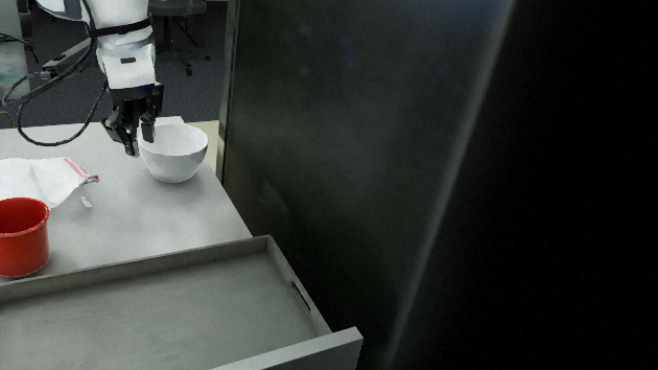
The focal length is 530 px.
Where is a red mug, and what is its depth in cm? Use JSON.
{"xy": [4, 241], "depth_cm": 71.0}
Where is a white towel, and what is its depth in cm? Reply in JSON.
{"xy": [48, 184], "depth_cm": 89.6}
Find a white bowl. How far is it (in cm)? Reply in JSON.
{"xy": [181, 140], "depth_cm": 106.3}
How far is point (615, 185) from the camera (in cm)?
69.4
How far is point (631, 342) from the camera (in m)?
1.06
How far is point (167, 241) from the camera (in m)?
0.86
